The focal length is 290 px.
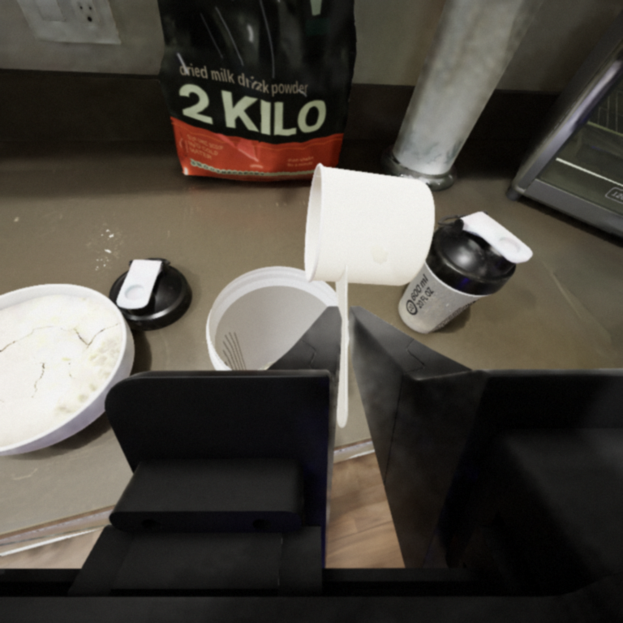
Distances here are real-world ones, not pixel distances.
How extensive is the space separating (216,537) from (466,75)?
624mm

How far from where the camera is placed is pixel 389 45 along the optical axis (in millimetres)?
559

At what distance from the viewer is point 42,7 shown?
0.415 metres

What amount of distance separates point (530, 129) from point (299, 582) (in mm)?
1075

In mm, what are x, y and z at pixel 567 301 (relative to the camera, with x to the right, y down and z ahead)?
(425, -17, 482)

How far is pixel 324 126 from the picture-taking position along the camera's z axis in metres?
0.465

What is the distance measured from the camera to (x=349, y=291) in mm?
438

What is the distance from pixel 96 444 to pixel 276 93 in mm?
479

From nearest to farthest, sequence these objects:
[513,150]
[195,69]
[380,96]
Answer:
1. [195,69]
2. [380,96]
3. [513,150]

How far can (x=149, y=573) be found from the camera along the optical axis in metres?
0.034

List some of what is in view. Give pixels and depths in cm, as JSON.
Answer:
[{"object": "white bowl", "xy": [122, 364], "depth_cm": 27.6}, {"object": "black bottle lid", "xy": [168, 294], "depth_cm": 36.4}, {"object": "shaker bottle", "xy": [437, 303], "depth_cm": 34.8}, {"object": "creamy white food", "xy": [95, 320], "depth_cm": 30.6}, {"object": "paper towel roll", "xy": [454, 86], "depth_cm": 46.5}, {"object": "white plastic scoop", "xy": [360, 237], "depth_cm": 10.4}]

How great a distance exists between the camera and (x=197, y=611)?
0.026 m

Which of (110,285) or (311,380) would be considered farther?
(110,285)

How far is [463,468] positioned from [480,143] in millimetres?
931

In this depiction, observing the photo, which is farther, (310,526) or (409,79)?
(409,79)

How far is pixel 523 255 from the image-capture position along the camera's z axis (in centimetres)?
27.7

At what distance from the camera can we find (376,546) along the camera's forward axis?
102.9cm

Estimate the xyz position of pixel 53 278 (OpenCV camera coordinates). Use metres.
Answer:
(-0.345, -0.044, 0.388)
